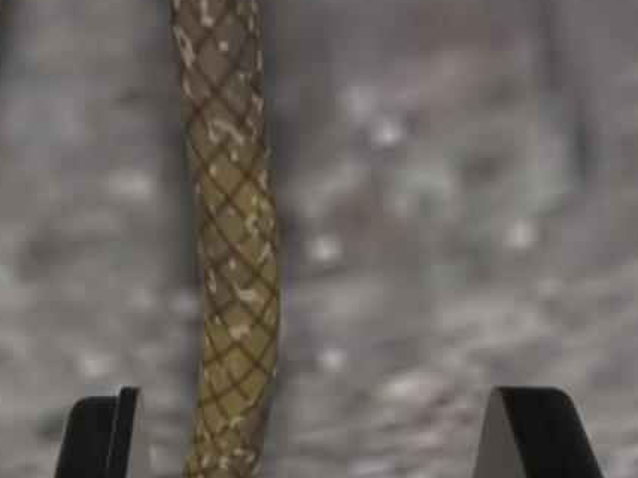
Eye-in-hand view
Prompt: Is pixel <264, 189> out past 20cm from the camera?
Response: no

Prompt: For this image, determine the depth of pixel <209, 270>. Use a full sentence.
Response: Pixel <209, 270> lies at roughly 10.6cm from the camera.

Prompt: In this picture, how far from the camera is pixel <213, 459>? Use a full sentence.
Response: The depth of pixel <213, 459> is 12.1cm.

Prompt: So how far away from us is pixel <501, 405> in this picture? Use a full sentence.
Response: Relative to the camera, pixel <501, 405> sits at a depth of 7.8cm.

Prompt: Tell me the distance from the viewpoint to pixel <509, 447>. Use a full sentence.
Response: The depth at pixel <509, 447> is 7.5cm.

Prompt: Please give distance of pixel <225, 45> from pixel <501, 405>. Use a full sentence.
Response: Measured point to point, pixel <225, 45> and pixel <501, 405> are 4.2cm apart.

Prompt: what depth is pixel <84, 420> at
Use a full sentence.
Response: The depth at pixel <84, 420> is 7.4cm.

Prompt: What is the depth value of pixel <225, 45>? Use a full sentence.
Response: Relative to the camera, pixel <225, 45> sits at a depth of 9.1cm.

